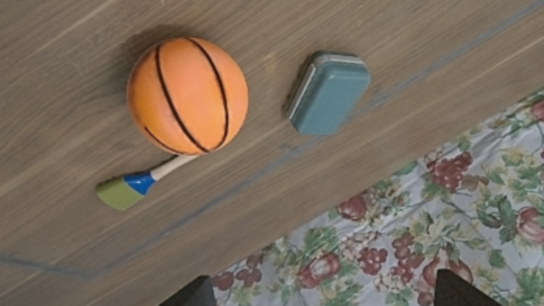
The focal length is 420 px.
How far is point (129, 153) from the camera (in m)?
0.534
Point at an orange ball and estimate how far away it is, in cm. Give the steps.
Pixel: (179, 97)
Edge pixels: (126, 96), (248, 96)
Size in the image = 248 - 126 = 122 px
Real size ~ 11.2 cm
Distance = focal length * real size / size in the image = 420 * 11.2 / 122 = 38.6 cm
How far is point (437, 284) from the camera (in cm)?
10.8
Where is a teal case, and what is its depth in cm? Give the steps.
Pixel: (330, 107)
Edge pixels: (308, 134), (348, 53)
Size in the image = sqrt((348 - 308)**2 + (134 - 53)**2) = 90 px
Real size ~ 11.8 cm
Distance = focal length * real size / size in the image = 420 * 11.8 / 90 = 55.1 cm
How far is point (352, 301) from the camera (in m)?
0.825
